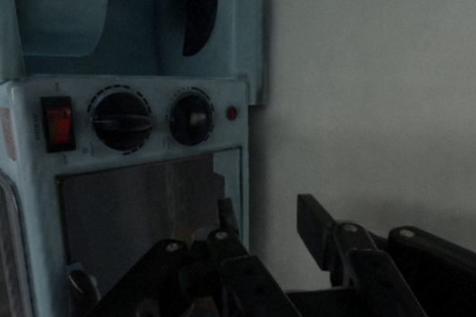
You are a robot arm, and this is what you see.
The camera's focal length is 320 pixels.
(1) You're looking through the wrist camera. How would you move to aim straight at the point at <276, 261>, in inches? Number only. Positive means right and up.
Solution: 1.6, -4.3
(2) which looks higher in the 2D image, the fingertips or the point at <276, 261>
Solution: the fingertips
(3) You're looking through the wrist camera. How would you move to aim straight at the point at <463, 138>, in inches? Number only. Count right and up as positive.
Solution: 4.7, 1.3
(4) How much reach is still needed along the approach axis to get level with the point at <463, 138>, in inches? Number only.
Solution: 1.0
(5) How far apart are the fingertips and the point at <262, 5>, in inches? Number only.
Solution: 7.3
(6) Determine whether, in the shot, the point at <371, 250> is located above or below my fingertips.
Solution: below
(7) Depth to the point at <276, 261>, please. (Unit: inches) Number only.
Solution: 12.4
